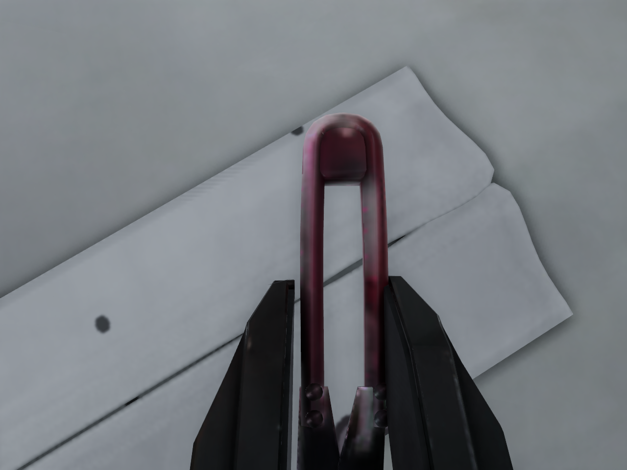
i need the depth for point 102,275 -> Maybe 17.7 cm.
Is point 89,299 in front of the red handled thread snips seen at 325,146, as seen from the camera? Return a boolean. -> False
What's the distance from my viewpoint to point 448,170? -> 18.2 cm.
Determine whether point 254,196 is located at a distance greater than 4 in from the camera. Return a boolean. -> True
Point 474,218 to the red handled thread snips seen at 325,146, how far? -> Estimated: 7.2 cm.
